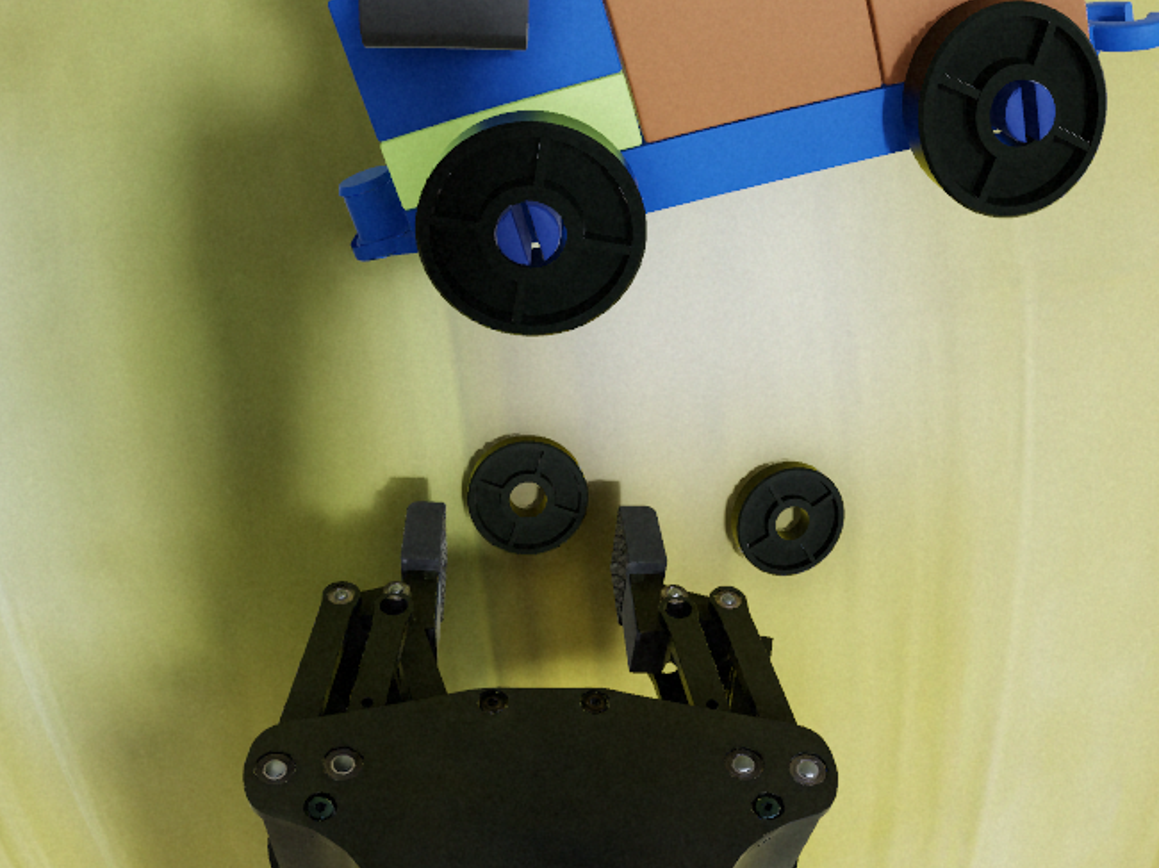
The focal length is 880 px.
- Grasp planning: width of the wheel seen at (493, 519) (centimetres)? No need to be exact. Say it as you would aloud.
- Three centimetres.
